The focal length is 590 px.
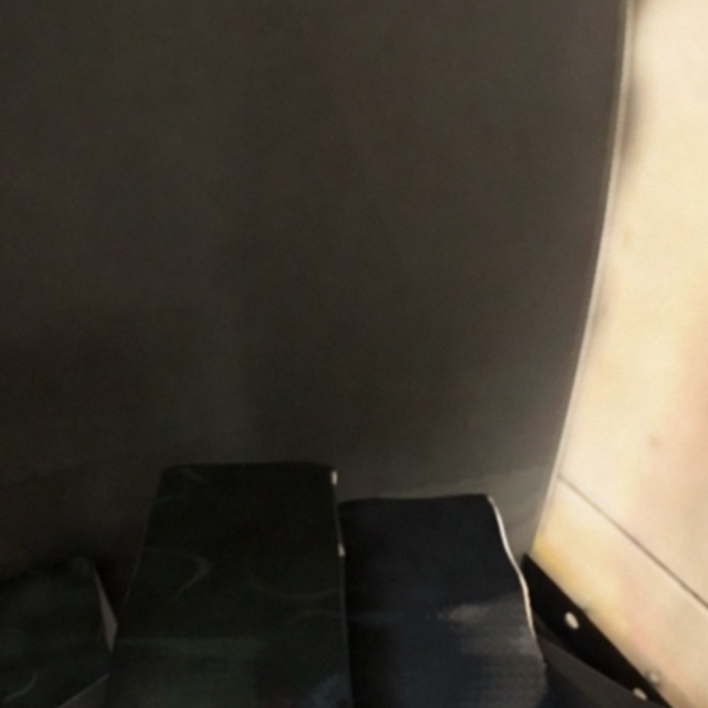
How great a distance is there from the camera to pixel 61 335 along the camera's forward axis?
130 mm

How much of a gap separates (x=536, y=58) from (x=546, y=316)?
0.09 metres

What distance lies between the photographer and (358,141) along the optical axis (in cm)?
14.4

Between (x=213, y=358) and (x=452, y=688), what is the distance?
103 mm

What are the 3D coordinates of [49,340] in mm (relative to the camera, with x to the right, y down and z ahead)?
(-74, -4, 129)

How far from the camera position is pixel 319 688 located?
0.229 feet

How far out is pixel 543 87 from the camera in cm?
16.1

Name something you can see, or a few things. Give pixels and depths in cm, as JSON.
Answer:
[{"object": "soap bar", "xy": [188, 665], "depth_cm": 7.3}]

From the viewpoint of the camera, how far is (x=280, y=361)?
16.2 centimetres

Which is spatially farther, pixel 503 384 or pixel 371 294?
pixel 503 384

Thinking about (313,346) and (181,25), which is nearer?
(181,25)

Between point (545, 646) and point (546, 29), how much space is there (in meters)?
0.16

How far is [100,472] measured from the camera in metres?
0.15

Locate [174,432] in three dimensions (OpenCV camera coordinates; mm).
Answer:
(-50, 21, 156)

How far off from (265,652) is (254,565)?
1.7 cm

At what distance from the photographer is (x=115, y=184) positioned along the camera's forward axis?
12.2cm

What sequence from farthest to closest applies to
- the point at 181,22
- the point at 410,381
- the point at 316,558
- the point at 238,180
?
the point at 410,381, the point at 238,180, the point at 181,22, the point at 316,558

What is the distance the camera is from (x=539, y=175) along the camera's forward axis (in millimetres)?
175
